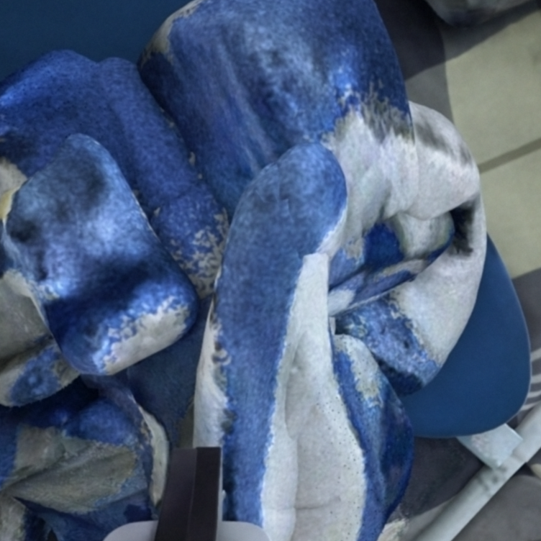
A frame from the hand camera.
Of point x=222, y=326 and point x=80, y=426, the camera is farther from point x=80, y=426.
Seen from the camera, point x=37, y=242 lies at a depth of 0.227 m.
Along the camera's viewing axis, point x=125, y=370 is 0.287 m out.
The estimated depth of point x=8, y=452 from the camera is 0.267 m.
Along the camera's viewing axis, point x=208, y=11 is 0.244 m out.
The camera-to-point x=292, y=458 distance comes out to 0.258 m.
